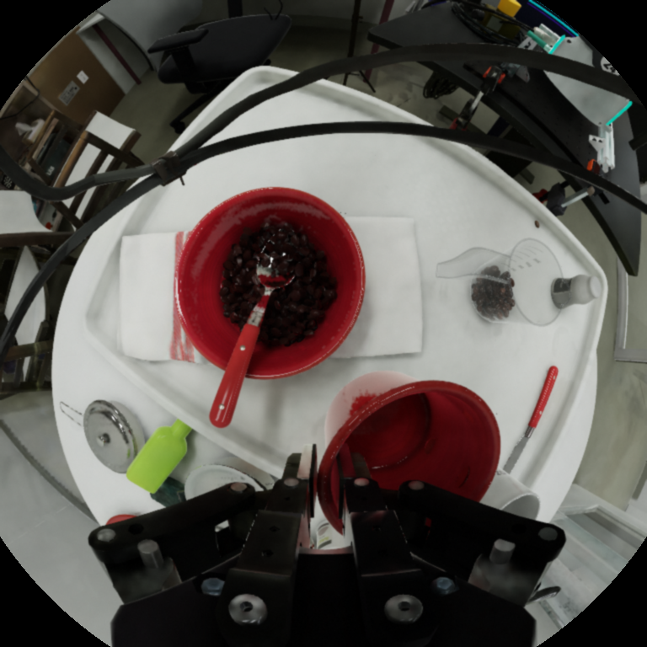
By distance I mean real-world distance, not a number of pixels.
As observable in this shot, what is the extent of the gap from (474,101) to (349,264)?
1.031 feet

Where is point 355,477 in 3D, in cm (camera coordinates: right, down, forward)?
(1.2, 5.8, 8.9)

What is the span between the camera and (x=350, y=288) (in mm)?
218

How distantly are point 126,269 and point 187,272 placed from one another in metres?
0.107

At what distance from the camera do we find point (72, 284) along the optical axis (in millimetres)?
272

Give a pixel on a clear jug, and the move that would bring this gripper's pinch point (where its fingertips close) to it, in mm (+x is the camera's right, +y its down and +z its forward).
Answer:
(543, 299), offset (229, -96, 88)

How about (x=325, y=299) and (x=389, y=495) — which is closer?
(x=389, y=495)

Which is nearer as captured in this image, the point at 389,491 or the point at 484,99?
the point at 389,491

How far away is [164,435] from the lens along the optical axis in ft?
0.772

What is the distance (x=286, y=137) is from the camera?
0.084 m

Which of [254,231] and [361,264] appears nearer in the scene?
[361,264]

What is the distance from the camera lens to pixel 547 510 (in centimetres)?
26.1

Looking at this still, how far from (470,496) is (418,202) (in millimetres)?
285

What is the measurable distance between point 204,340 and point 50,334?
100.8 centimetres

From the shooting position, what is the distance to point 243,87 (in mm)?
263

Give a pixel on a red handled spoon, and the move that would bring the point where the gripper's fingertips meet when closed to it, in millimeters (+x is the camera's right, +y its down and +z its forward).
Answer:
[238, 370], offset (-65, -35, 70)

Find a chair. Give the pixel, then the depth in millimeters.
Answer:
(80, 161), 627 millimeters

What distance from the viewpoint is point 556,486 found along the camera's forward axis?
0.863 ft

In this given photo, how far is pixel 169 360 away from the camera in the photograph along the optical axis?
10.37 inches

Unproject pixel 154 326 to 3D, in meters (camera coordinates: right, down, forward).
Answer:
(-0.186, 0.003, 0.254)
